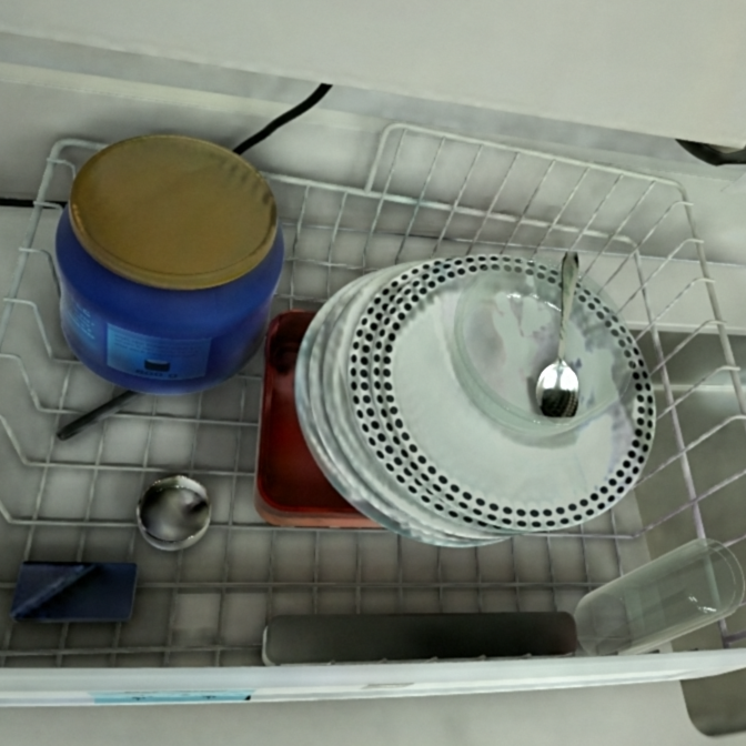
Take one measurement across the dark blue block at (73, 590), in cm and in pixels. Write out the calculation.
Physical size ≈ 4.0 cm
Opposite edges: (73, 561), (73, 621)
Size in pixels = 621 - 561 = 60 px
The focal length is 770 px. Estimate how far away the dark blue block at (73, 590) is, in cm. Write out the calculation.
Distance = focal length * physical size / size in pixels = 770 * 4.0 / 60 = 51.3 cm
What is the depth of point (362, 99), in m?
0.691
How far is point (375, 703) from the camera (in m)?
0.596
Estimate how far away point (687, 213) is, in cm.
73.6
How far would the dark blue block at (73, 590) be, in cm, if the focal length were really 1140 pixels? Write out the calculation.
Distance = focal length * physical size / size in pixels = 1140 * 4.0 / 60 = 76.0 cm
